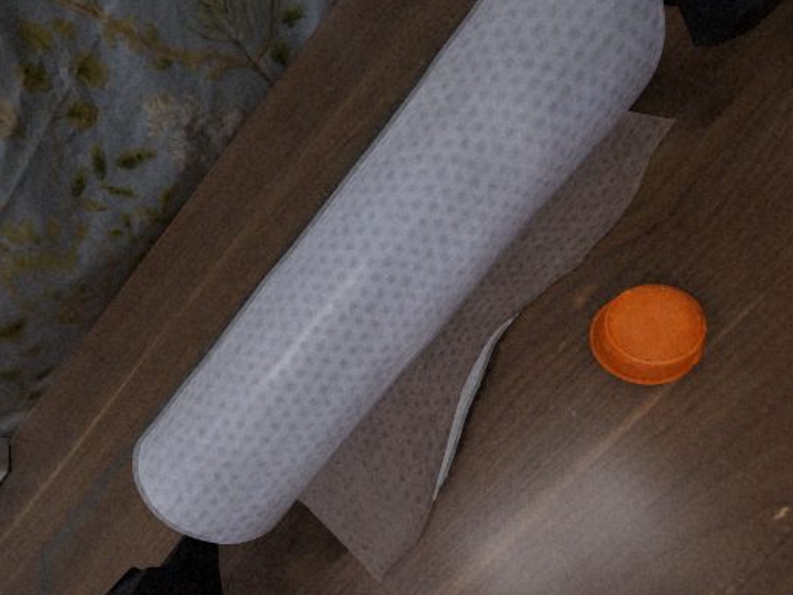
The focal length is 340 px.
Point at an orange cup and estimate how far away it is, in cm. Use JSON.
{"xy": [652, 352], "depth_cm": 19.4}
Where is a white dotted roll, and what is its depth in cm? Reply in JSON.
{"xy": [479, 141], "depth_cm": 18.9}
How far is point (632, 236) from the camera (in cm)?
24.4
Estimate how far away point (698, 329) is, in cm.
18.7
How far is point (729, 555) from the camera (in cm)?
18.2
